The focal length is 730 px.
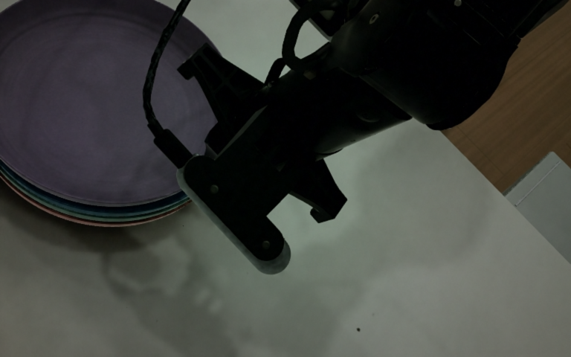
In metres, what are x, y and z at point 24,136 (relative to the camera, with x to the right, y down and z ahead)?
(-0.191, -0.031, 0.533)

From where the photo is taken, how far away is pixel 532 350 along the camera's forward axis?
637mm

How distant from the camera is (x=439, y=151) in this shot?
71.8cm

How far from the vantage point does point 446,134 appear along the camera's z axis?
1.800 m

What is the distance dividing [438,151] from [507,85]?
1.351 metres

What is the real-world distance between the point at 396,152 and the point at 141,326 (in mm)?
301

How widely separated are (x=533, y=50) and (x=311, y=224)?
166.7cm

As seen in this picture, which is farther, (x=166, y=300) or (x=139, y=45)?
(x=139, y=45)

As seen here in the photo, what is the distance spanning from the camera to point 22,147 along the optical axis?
1.729ft

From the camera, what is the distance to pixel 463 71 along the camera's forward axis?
34.8 centimetres

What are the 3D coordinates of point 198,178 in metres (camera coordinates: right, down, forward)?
(-0.049, 0.000, 0.410)

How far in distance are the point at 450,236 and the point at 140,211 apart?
11.70 inches

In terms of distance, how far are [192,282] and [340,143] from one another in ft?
0.665

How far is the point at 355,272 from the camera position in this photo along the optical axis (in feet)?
2.019

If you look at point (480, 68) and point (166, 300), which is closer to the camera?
point (480, 68)

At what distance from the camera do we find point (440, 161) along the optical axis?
712 mm

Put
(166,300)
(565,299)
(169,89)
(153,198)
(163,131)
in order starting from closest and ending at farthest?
(163,131) < (153,198) < (166,300) < (169,89) < (565,299)

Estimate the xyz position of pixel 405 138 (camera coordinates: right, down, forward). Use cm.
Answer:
(11.8, -3.9, 71.2)

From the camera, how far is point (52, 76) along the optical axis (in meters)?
0.566

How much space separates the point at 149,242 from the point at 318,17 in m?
0.725

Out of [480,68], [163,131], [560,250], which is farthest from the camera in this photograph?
[560,250]

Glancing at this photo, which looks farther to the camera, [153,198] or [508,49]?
[153,198]

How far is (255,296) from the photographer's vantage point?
1.880ft
